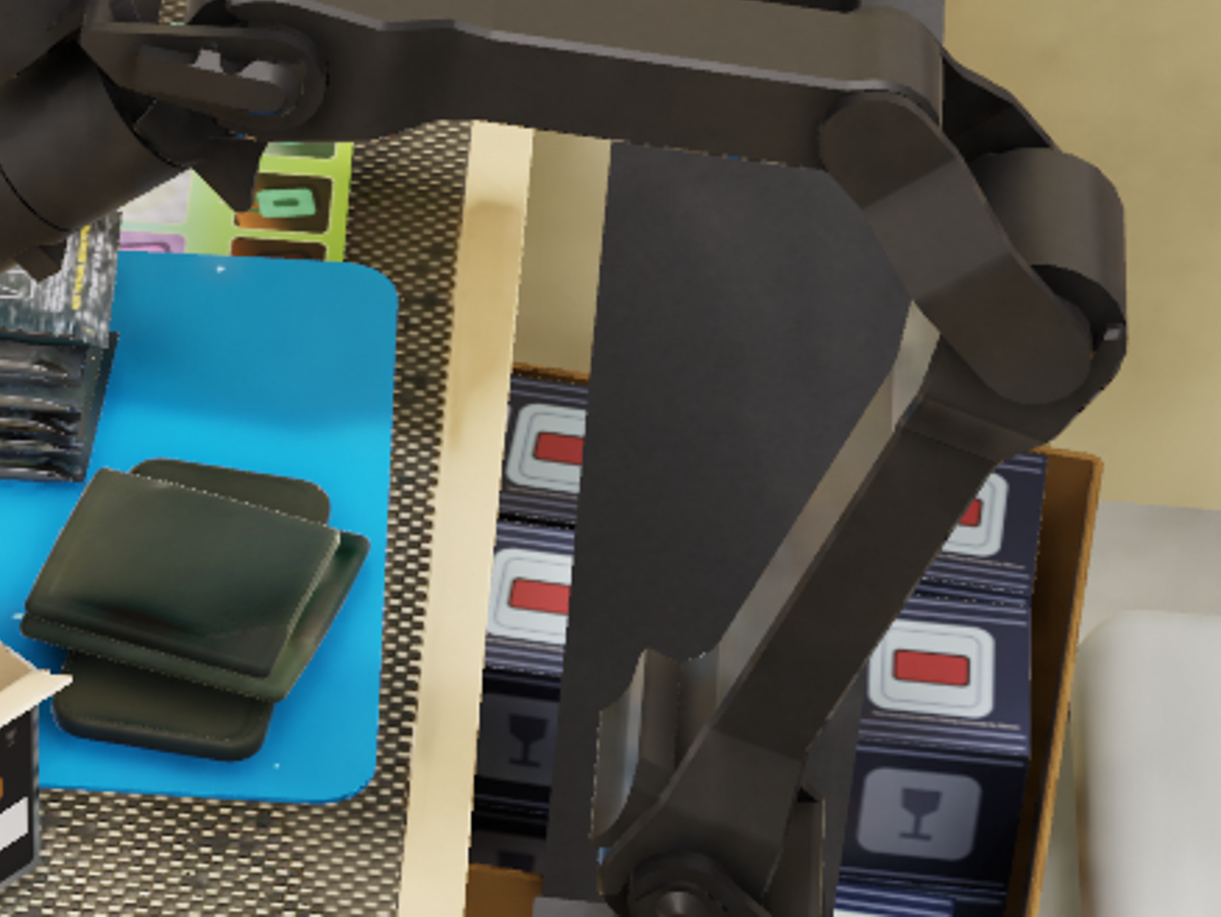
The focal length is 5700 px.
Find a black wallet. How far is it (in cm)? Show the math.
Location: (118, 589)
Endpoints: (53, 548), (331, 621)
Apparent span = √((331 - 53)² + (621 - 548)²) = 287 px
Real span ≈ 11.0 cm
Distance from the camera = focal length × real span / apparent span = 5700 × 11.0 / 287 = 218.5 cm
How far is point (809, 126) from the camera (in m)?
1.733
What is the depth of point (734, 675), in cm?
188.5
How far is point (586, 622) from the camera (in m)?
2.635
